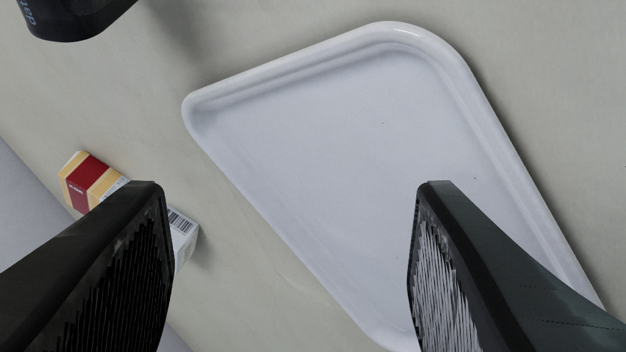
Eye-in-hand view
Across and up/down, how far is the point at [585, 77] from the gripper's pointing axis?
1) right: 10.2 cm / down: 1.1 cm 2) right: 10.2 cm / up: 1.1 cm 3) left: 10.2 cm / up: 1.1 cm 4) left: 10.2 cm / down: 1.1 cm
1)
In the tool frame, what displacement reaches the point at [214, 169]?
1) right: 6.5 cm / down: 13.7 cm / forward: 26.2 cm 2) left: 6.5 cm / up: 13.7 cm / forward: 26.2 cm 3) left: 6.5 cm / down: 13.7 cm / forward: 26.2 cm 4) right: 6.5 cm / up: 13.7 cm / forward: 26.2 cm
3)
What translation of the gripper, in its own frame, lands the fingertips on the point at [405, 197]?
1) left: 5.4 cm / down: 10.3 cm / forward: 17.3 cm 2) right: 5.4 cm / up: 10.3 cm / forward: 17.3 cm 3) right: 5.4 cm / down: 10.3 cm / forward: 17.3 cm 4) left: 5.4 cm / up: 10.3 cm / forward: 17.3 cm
3)
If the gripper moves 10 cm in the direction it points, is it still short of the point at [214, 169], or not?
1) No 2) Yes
2)
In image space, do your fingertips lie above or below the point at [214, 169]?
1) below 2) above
1)
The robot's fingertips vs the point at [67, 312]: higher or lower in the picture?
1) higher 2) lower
1)
